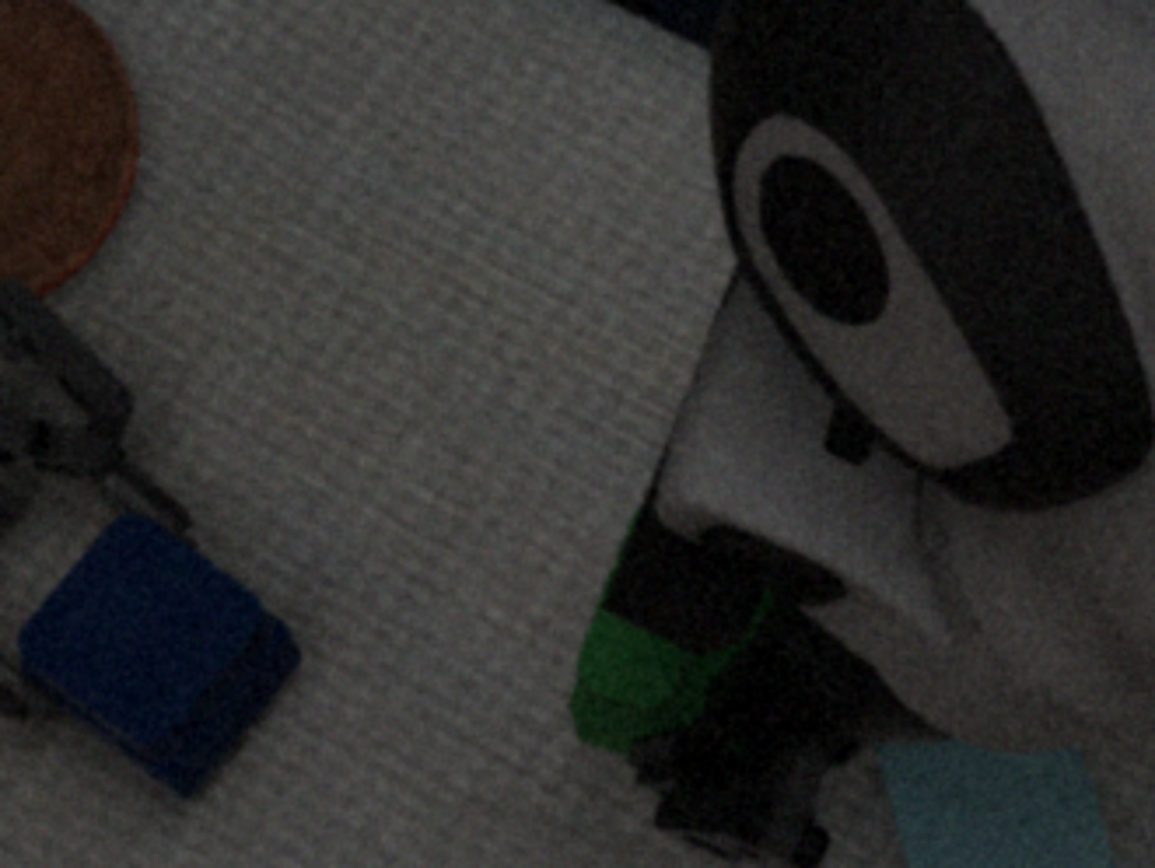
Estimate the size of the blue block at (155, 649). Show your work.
Real size ≈ 7.8 cm
Endpoints: (66, 577), (247, 724)
Size in pixels = √((247 - 66)² + (724 - 577)²) = 233 px
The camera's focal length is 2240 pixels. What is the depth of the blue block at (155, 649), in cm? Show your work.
Depth = focal length · real size / size in pixels = 2240 · 7.8 / 233 = 75.0 cm
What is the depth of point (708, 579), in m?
0.48
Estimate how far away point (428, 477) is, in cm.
79.7
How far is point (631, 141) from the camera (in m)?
0.83
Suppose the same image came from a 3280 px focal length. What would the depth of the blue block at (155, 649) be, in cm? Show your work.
Depth = focal length · real size / size in pixels = 3280 · 7.8 / 233 = 109.8 cm
